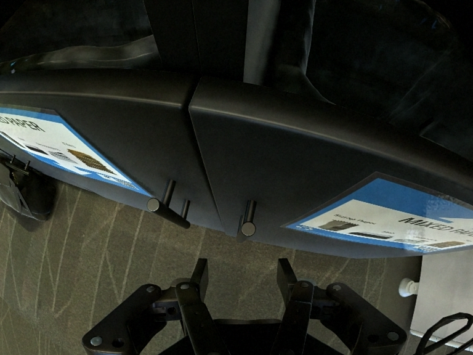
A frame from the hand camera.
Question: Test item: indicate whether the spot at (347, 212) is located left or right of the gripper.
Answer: Right.

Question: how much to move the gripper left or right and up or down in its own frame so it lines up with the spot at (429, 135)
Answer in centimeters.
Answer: Right by 35.3 centimeters, up by 13.0 centimeters.

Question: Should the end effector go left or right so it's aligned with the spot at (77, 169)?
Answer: Left.

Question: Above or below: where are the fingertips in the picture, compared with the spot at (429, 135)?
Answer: Below.

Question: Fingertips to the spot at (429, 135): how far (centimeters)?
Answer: 40.9 centimeters.

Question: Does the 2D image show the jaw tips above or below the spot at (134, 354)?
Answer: Above.

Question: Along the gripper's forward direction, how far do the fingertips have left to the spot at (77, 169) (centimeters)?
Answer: 12.6 centimeters.

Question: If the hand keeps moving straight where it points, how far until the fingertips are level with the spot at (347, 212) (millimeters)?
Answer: 10 millimeters.

